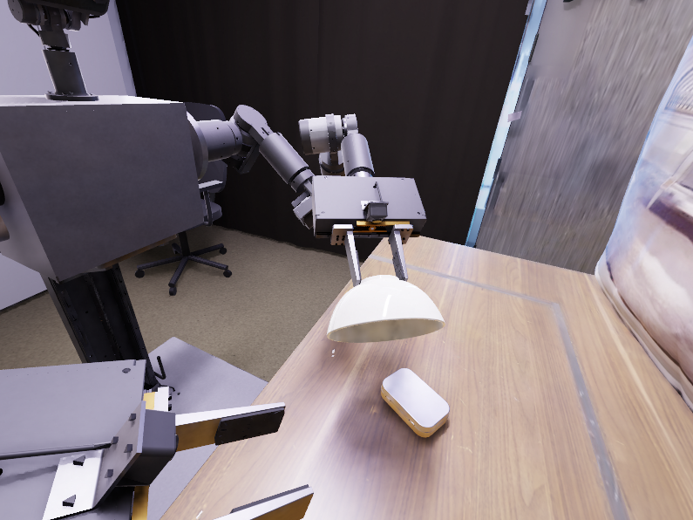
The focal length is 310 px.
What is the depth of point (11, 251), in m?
0.515
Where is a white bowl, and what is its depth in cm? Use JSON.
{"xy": [365, 319], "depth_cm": 31.8}
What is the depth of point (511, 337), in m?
0.617
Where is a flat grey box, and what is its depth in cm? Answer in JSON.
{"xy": [415, 403], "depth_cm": 44.6}
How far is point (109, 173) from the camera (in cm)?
51.0
